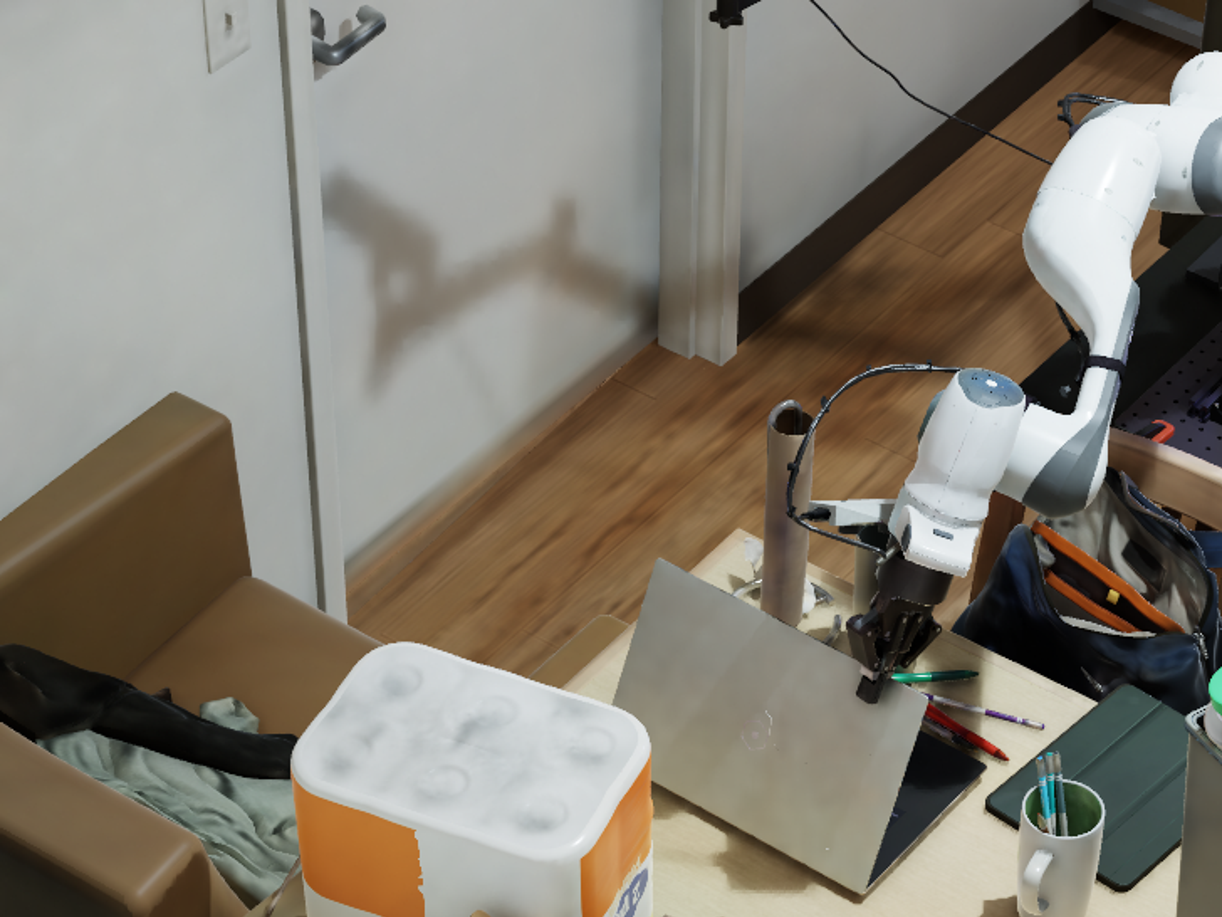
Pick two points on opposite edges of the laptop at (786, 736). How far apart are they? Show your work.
Actual span ≈ 37.1 cm
Edges: (628, 650), (937, 819)
Apparent span = √((937 − 628)² + (819 − 650)²) = 352 px
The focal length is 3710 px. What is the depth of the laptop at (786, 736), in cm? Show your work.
Depth = focal length × actual span / apparent span = 3710 × 37.1 / 352 = 391.0 cm
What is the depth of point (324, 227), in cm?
482.7
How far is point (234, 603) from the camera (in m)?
4.583
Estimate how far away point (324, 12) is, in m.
4.632
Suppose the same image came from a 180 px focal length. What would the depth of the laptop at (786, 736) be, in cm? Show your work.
Depth = focal length × actual span / apparent span = 180 × 37.1 / 352 = 19.0 cm
